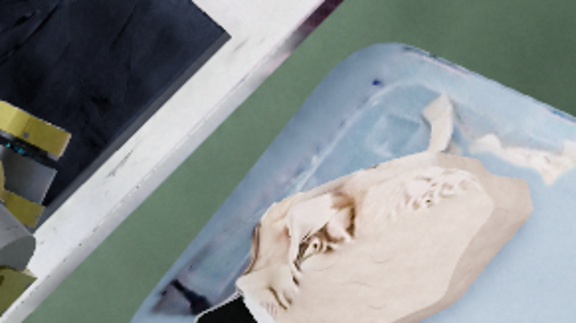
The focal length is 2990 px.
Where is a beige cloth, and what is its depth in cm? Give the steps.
Position in the image: (420, 244)
Edge pixels: (253, 315), (502, 176)
Span in pixels = sqrt((502 - 253)^2 + (315 - 176)^2) = 285 px
Actual span: about 24.0 cm
Distance = focal length * actual span / span in pixels = 2990 * 24.0 / 285 = 251.8 cm
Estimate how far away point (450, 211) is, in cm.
243.0
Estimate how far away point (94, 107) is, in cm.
253.0
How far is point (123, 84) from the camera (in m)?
2.53
